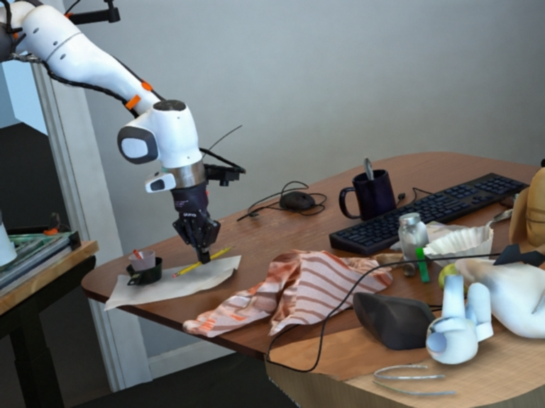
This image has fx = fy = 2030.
> depth from camera for the black mug at pixel (377, 205)
Give it in centimeters. Tell me briefly.
The black mug at pixel (377, 205) appears at a camera distance of 445 centimetres.
> So how far away from us is the striped cloth at pixel (314, 295) in this picture in centimeters? Tell me briefly.
The range from the camera to the striped cloth at pixel (314, 295) is 393 centimetres.
> Find the depth of the white gadget at pixel (478, 299). Give it in centimeters. Tell me briefly.
The white gadget at pixel (478, 299) has a depth from the camera of 352 centimetres.
> How far does pixel (393, 242) lie from the point of view of this shot in centimeters? Tell me briefly.
Measured from the camera, pixel (393, 242) is 427 centimetres away.
